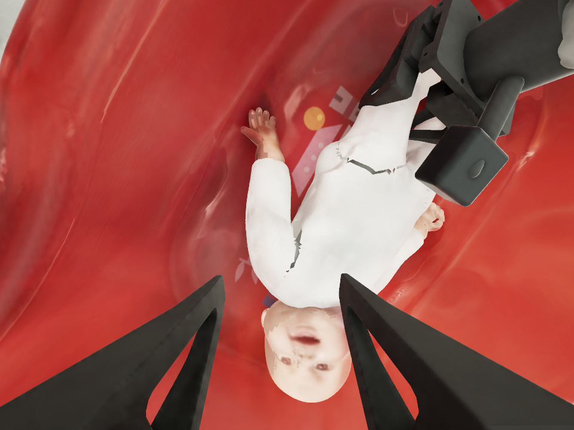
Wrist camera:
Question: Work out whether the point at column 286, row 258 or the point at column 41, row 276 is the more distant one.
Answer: the point at column 286, row 258

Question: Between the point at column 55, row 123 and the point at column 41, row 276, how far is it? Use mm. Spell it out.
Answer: eighty millimetres

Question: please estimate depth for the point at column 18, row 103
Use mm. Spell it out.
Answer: seventy-eight millimetres

